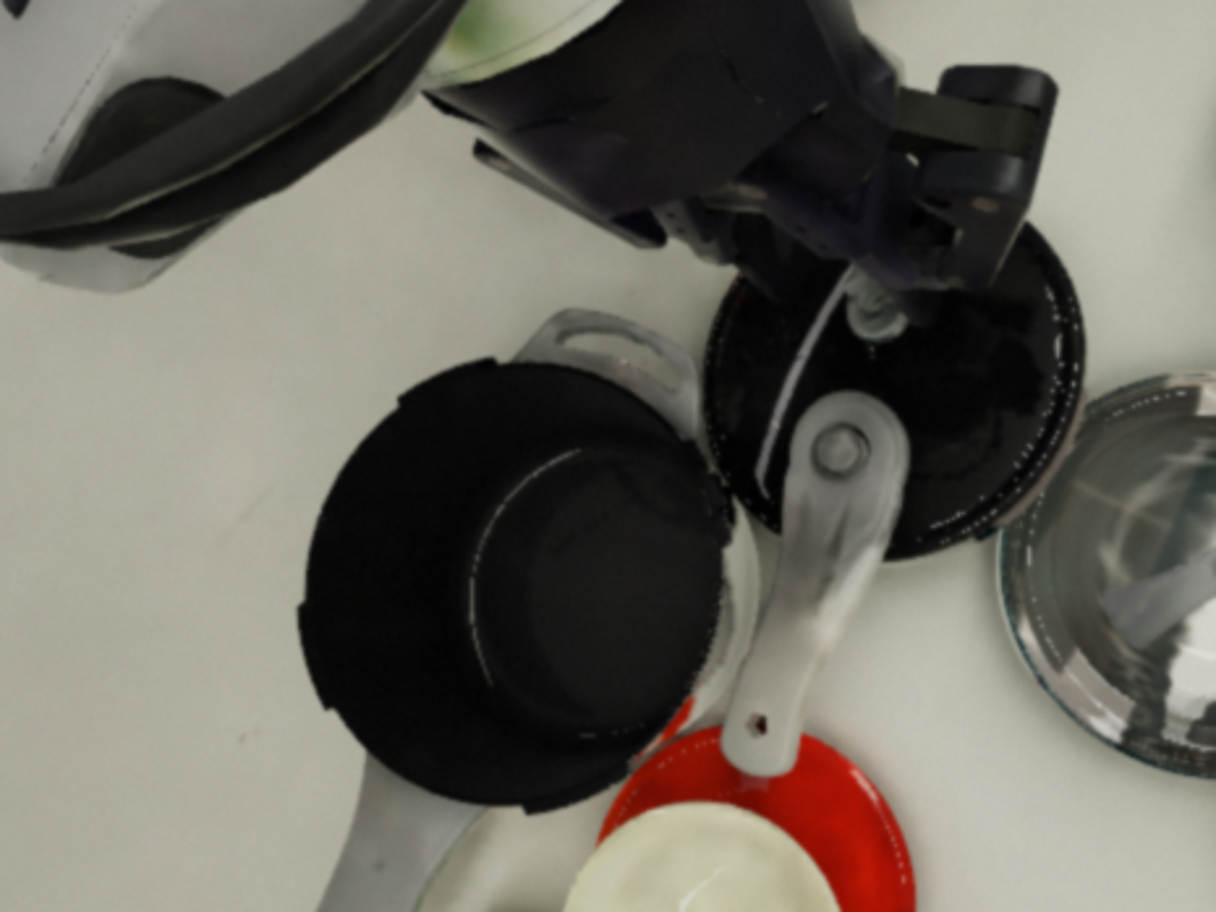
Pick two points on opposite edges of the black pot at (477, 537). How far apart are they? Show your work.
Real size ≈ 10.4 cm
Edge pixels: (318, 517), (585, 799)
Size in the image = √((585 - 318)² + (799 - 517)²) = 388 px
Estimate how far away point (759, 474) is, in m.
0.33
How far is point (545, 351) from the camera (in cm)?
29.0
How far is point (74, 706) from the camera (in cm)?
37.3
